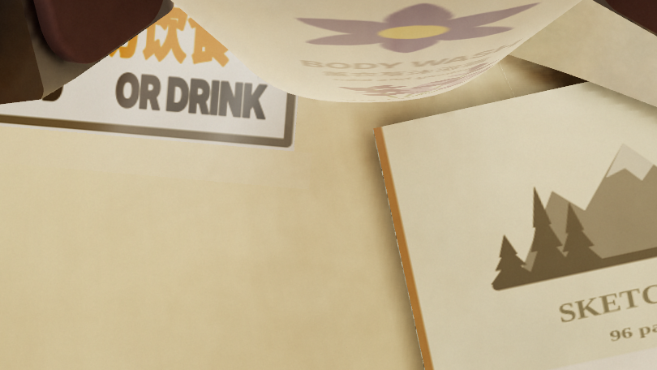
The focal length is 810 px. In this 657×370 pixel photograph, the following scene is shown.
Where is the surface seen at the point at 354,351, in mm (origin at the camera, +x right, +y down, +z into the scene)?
(10, 64, 312)

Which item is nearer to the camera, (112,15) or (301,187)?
(112,15)

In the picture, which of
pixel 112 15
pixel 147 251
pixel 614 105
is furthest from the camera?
pixel 147 251

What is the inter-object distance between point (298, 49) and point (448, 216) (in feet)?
0.614

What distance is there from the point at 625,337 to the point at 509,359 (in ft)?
0.142

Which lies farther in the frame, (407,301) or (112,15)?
(407,301)

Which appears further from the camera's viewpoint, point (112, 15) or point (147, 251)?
point (147, 251)

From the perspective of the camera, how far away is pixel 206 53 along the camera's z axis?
0.309 metres

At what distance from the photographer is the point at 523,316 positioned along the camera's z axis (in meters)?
0.298

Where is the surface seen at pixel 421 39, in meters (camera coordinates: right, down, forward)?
(0.012, -0.019, 0.108)

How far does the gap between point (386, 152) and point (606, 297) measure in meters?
0.097

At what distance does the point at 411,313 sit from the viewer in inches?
12.22

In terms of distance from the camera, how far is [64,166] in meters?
0.313

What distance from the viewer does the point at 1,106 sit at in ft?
1.026

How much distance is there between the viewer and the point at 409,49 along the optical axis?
11.7 cm

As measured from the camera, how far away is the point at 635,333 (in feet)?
0.974

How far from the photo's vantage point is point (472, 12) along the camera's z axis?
0.093 m

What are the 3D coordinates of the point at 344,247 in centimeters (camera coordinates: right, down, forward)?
(0.6, 2.4, 31.0)

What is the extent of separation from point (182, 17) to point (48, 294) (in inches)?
4.68

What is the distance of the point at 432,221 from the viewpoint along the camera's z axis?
0.975ft

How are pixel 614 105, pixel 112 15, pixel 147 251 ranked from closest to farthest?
pixel 112 15, pixel 614 105, pixel 147 251

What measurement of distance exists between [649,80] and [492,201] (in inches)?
2.71

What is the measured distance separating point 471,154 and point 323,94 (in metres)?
0.110
